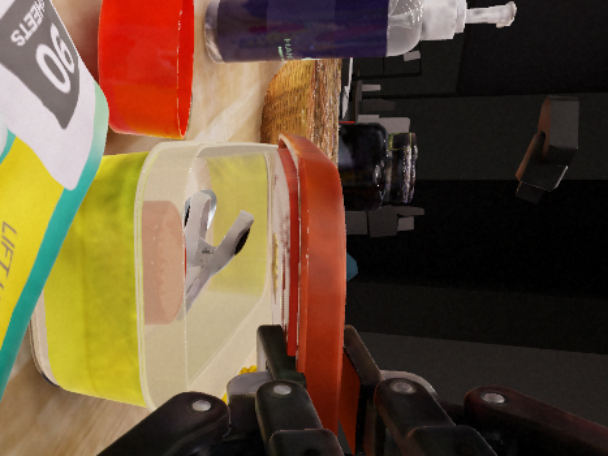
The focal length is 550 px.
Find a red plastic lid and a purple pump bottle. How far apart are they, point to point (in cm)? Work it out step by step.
Red plastic lid: pixel (294, 228), depth: about 14.5 cm
Purple pump bottle: pixel (357, 25), depth: about 37.9 cm
Offset in the image plane: about 17.2 cm
Depth offset = 37.9 - 14.5 = 23.4 cm
Total distance = sqrt(offset in the image plane^2 + depth offset^2) = sqrt(17.2^2 + 23.4^2) = 29.0 cm
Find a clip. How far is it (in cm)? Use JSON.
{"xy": [210, 265], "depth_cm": 35.6}
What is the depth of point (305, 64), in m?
0.578
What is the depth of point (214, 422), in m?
0.112
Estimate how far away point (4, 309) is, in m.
0.132
